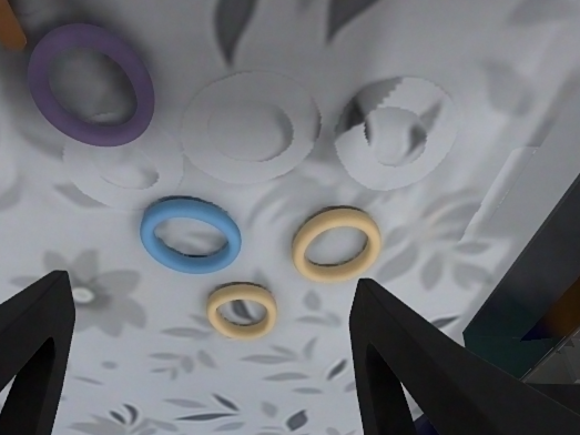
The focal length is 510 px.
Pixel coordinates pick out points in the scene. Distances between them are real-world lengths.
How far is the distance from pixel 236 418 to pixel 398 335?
28.8cm

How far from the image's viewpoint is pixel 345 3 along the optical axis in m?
0.147

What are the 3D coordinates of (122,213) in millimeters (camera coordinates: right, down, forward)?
(-67, -1, 199)

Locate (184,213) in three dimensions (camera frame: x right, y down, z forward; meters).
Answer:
(-0.040, -0.001, 0.190)

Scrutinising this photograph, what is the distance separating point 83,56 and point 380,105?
9.4 centimetres

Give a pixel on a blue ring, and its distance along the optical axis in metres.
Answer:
(195,266), 0.215 metres

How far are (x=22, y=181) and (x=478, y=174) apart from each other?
0.556 feet

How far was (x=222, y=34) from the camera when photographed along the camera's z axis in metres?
0.150

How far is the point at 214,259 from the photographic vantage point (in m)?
0.215

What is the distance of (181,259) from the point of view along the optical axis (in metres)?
0.215

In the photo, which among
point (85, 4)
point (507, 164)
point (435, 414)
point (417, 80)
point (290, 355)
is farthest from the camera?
point (290, 355)

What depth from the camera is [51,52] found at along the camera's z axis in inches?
5.56

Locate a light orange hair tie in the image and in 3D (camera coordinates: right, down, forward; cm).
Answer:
(331, 222), at (1.5, 0.2, 19.9)

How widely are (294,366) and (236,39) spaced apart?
20.2 centimetres

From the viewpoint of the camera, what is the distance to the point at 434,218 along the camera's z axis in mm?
212

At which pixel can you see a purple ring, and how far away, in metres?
(112, 138), 0.164 metres

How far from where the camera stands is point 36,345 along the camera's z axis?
0.291 ft

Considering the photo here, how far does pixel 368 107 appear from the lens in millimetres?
172

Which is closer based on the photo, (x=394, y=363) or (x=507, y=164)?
(x=394, y=363)

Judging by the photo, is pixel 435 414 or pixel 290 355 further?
pixel 290 355
